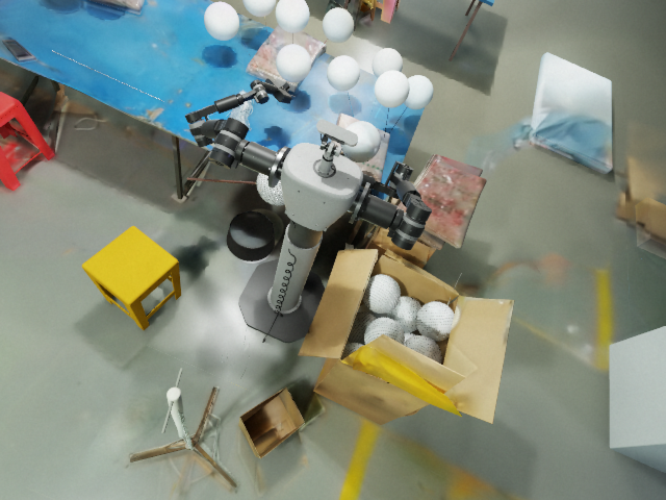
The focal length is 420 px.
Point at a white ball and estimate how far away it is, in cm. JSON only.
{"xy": [288, 15], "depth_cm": 238.6}
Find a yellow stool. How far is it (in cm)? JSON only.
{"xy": [120, 265], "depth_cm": 213.9}
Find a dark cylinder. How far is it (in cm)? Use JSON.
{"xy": [252, 240], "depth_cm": 274.3}
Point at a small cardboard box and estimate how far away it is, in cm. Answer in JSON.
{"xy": [264, 422], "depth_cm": 235.6}
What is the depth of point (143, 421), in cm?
223.6
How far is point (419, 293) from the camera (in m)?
2.325
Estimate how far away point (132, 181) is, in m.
2.917
